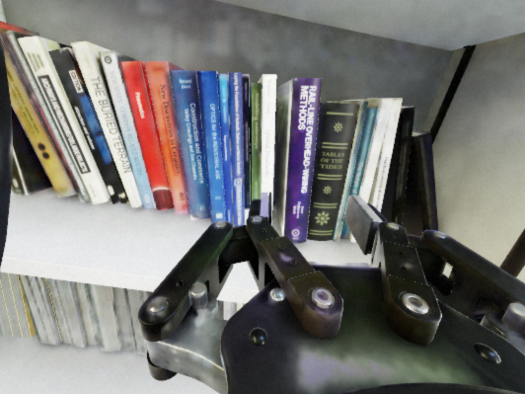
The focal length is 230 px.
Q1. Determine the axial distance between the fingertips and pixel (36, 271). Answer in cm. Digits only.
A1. 3.5

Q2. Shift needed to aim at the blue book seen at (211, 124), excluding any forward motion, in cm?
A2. left by 10.8 / up by 3.8

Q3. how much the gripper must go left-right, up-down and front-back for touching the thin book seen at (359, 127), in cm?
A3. right by 10.4 / up by 3.2 / forward by 19.3

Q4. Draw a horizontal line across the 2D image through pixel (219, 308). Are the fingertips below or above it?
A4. above

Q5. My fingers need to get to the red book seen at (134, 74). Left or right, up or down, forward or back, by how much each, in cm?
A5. left by 21.5 / up by 10.3 / forward by 18.1

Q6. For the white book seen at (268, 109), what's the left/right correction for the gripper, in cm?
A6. left by 2.9

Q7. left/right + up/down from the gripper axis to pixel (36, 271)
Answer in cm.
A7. left by 28.1 / down by 10.6

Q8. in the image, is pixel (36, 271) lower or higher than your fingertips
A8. lower

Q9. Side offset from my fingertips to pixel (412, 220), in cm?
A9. right by 24.5

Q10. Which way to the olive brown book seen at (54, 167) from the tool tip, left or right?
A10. left

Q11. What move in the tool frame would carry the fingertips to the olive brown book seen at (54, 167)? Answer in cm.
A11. left by 35.3 / down by 2.7 / forward by 16.1

